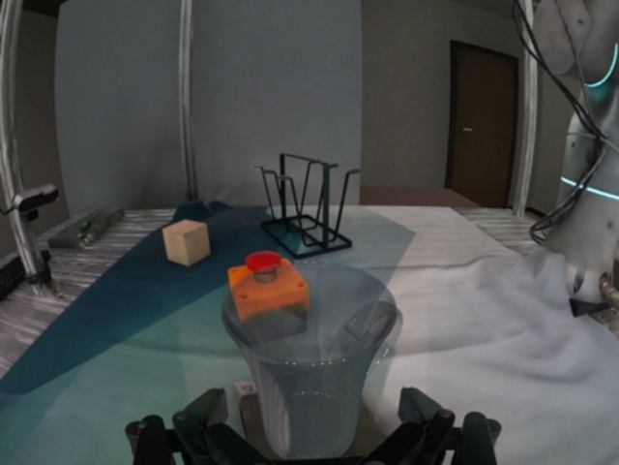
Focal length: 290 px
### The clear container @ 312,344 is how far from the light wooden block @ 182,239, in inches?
Just about 13.7 in.

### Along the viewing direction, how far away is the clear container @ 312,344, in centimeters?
It's about 19.8 cm away.

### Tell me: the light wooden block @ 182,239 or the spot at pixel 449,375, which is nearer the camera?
the spot at pixel 449,375

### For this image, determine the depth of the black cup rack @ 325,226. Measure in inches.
About 20.1 in.

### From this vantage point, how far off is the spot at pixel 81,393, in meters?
Its depth is about 0.204 m.

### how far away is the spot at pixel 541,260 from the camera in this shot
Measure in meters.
About 0.341 m.

